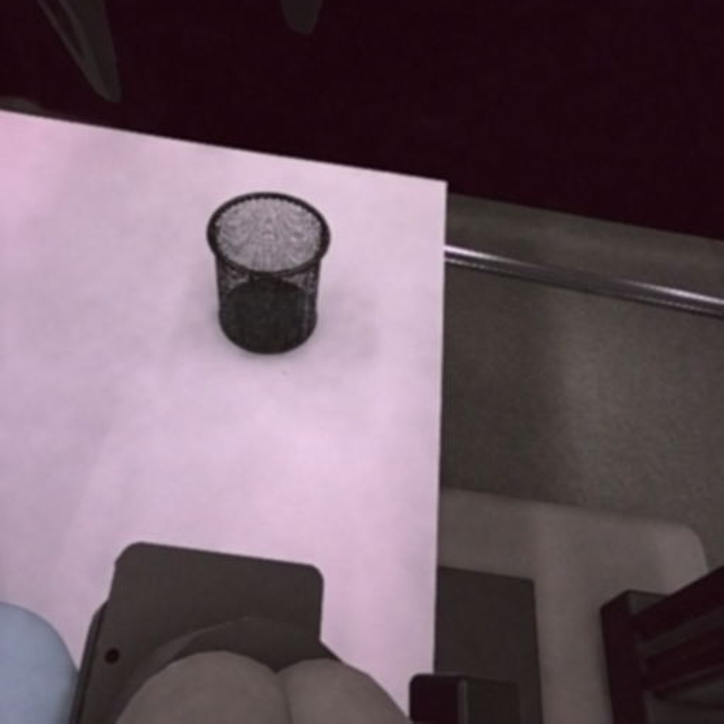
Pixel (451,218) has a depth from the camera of 1635 millimeters.
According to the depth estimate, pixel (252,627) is 145 millimeters from the camera.
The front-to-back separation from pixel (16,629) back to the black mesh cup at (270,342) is 305 millimeters.
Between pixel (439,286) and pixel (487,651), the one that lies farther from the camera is pixel (487,651).
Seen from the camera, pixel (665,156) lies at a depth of 1423 millimeters.
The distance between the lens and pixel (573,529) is 931 millimeters.
